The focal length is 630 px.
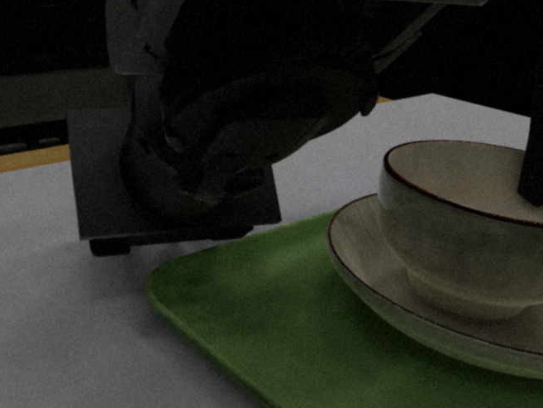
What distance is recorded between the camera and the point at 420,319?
0.28m

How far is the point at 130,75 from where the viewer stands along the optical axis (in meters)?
1.96

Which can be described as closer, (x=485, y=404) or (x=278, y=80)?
(x=278, y=80)

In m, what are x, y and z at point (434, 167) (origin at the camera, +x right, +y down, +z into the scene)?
(0.092, -0.020, 0.382)

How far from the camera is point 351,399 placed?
0.28 m

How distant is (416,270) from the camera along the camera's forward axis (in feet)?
1.04

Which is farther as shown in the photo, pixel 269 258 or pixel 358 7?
pixel 269 258

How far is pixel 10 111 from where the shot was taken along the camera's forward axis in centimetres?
181.0

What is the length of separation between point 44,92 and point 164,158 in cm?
176.8

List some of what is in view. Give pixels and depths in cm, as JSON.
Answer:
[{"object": "white ceramic bowl", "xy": [488, 267], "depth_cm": 29.0}]

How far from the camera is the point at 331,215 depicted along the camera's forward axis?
0.43 m

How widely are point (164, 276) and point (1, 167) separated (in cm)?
29.4

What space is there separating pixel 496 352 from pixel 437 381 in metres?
0.04

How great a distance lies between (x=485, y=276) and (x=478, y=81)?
155.6cm

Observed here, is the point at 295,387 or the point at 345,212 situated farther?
the point at 345,212

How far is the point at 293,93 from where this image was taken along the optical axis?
0.19 metres

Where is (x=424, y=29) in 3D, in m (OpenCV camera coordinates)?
(0.424, -0.489, 1.892)

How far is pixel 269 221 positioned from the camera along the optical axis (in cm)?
32.3
